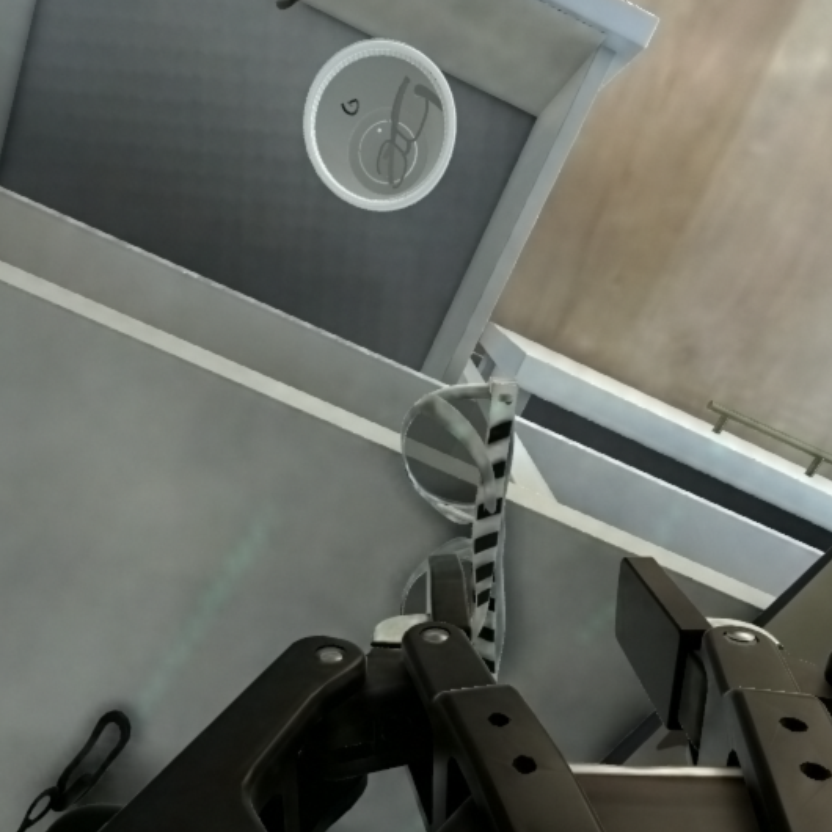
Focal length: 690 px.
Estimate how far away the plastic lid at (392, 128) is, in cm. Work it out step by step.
True span ≈ 11.7 cm
Edge pixels: (306, 107), (454, 144)
Span in the image = √((454 − 306)² + (144 − 107)²) = 153 px
Depth = focal length × true span ÷ span in the image = 690 × 11.7 ÷ 153 = 52.8 cm
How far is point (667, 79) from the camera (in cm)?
74.5
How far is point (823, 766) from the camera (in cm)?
8.2
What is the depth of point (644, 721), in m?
0.284
